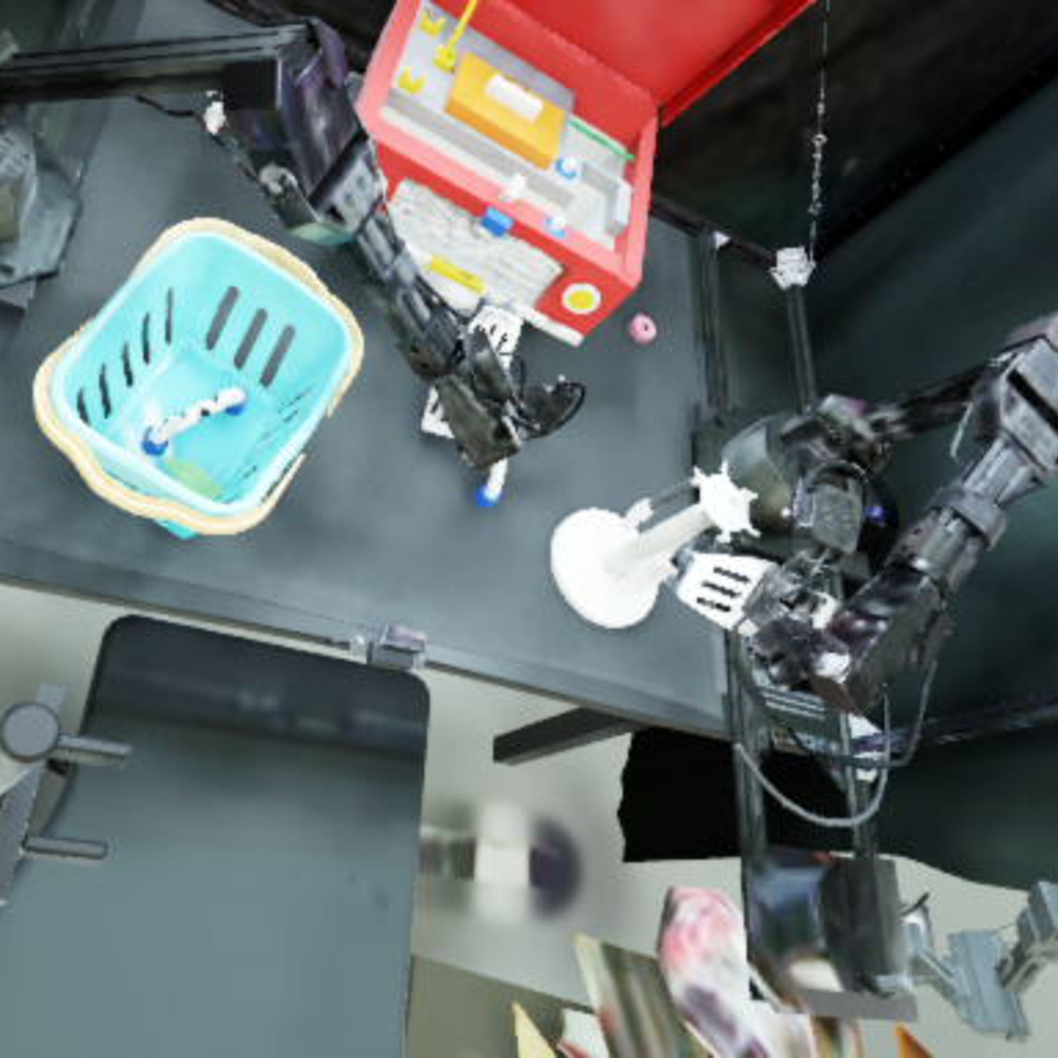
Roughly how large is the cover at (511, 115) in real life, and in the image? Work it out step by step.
Real span ≈ 12.2 cm
Opposite edges: (452, 80), (557, 143)
Span in pixels = √((557 − 452)² + (143 − 80)²) = 122 px
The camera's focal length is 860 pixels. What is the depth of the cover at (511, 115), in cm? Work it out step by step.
Distance from the camera = focal length × real span ÷ span in pixels = 860 × 12.2 ÷ 122 = 86.0 cm
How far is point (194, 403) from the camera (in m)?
0.814
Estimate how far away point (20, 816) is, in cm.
39.9
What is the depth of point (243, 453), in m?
0.817
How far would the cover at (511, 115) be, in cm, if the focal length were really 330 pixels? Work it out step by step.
Distance from the camera = focal length × real span ÷ span in pixels = 330 × 12.2 ÷ 122 = 33.0 cm
